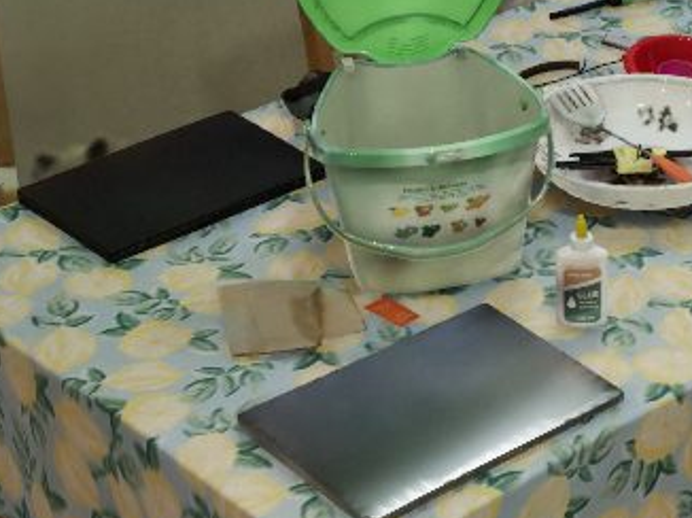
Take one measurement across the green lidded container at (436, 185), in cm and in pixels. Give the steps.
Physical span ≈ 24.2 cm
Edges: (316, 105), (517, 74)
Span in pixels = √((517 - 316)² + (105 - 74)²) = 203 px
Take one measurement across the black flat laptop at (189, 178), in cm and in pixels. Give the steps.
Physical span ≈ 33.4 cm
Edges: (57, 229), (286, 142)
Span in pixels = √((286 - 57)² + (229 - 142)²) = 245 px
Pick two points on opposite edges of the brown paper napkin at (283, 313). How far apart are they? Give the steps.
Physical span ≈ 15.6 cm
Edges: (223, 321), (356, 305)
Span in pixels = √((356 - 223)² + (321 - 305)²) = 134 px
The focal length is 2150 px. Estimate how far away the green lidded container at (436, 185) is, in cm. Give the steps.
Depth = focal length × physical span / span in pixels = 2150 × 24.2 / 203 = 256.3 cm
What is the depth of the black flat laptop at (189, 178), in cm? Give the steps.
Depth = focal length × physical span / span in pixels = 2150 × 33.4 / 245 = 293.1 cm
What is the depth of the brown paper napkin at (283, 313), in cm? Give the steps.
Depth = focal length × physical span / span in pixels = 2150 × 15.6 / 134 = 250.3 cm
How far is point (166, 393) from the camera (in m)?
2.378
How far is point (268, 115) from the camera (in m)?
2.984
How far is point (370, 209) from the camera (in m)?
2.487
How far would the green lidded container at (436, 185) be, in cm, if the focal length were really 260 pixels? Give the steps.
Depth = focal length × physical span / span in pixels = 260 × 24.2 / 203 = 31.0 cm
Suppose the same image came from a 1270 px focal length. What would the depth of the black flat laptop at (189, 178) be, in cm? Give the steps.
Depth = focal length × physical span / span in pixels = 1270 × 33.4 / 245 = 173.1 cm
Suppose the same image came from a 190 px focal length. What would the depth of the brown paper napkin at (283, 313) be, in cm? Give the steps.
Depth = focal length × physical span / span in pixels = 190 × 15.6 / 134 = 22.1 cm
